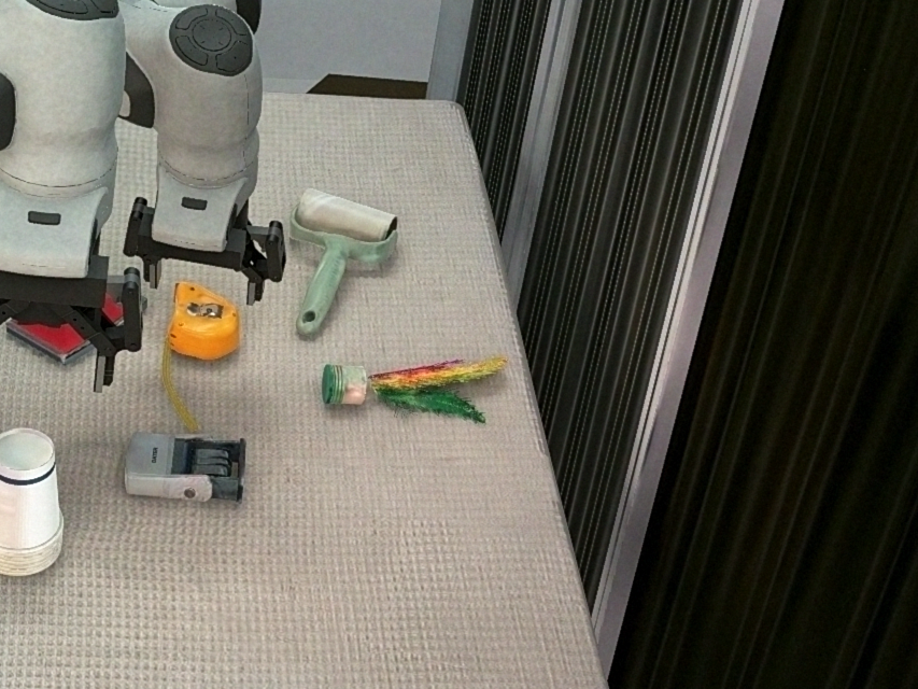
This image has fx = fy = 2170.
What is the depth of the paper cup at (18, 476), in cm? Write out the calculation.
True size ≈ 10.4 cm
Edge pixels: (18, 428), (18, 553)
Size in pixels = 553 − 428 = 125 px
Depth = focal length × true size ÷ size in pixels = 2170 × 10.4 ÷ 125 = 180.5 cm
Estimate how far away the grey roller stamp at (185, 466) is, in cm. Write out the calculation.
True size ≈ 10.5 cm
Edge pixels: (125, 463), (245, 470)
Size in pixels = √((245 − 125)² + (470 − 463)²) = 120 px
Depth = focal length × true size ÷ size in pixels = 2170 × 10.5 ÷ 120 = 189.9 cm
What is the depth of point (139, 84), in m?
1.80
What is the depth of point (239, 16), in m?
1.79
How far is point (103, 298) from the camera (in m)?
1.46
